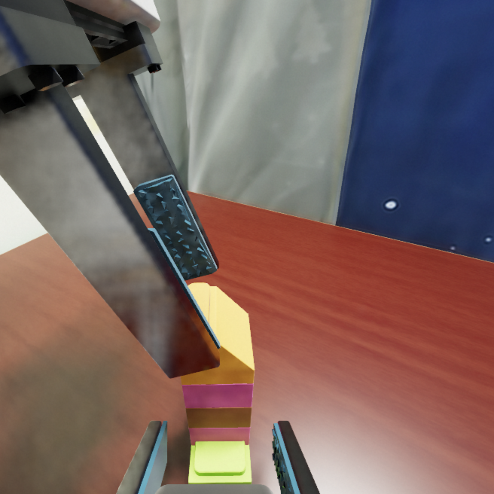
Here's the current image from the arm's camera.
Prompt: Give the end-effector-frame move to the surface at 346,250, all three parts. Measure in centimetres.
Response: 17 cm to the right, 10 cm up and 25 cm forward

